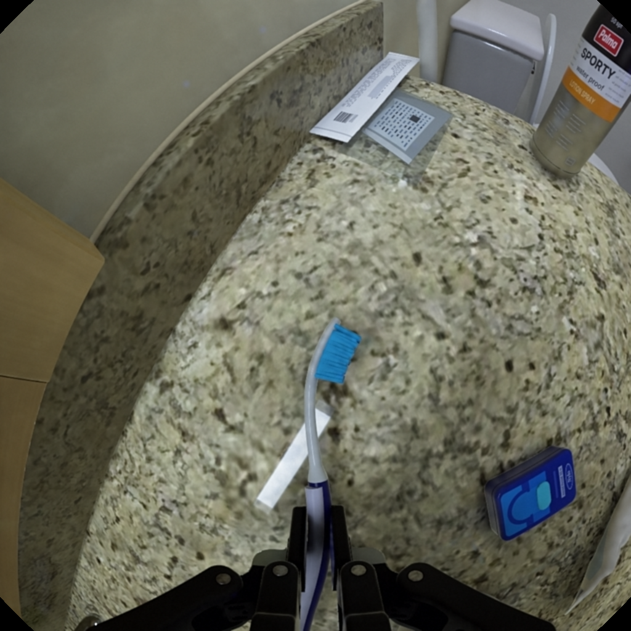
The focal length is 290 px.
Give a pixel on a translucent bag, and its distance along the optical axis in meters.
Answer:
(379,145), 0.187 meters

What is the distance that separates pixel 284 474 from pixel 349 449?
0.129 feet

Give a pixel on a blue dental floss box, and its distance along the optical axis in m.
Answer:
(549, 469), 0.107 m

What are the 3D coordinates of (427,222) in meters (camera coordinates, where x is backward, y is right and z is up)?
(-0.172, 0.073, 0.060)

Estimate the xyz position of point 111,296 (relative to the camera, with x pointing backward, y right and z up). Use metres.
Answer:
(-0.118, -0.099, 0.009)

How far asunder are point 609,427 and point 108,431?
343mm

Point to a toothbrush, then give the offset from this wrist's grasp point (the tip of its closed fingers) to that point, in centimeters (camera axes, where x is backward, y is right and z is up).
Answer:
(323, 357), offset (-1.1, 0.2, 7.7)

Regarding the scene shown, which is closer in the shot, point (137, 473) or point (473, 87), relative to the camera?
point (137, 473)

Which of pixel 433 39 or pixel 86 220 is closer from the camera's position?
pixel 86 220

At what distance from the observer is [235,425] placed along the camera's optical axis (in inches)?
6.17

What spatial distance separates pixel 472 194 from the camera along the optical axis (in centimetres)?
17.4

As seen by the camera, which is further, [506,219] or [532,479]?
[506,219]

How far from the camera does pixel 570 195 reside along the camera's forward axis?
0.163 meters

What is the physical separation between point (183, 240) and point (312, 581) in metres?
0.188

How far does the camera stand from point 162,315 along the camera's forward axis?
6.28 inches

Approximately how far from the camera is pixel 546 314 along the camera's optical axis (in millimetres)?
146

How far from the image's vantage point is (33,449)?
91mm

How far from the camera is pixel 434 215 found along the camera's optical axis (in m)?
0.173

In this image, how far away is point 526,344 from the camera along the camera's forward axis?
0.144 metres

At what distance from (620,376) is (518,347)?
0.104 meters
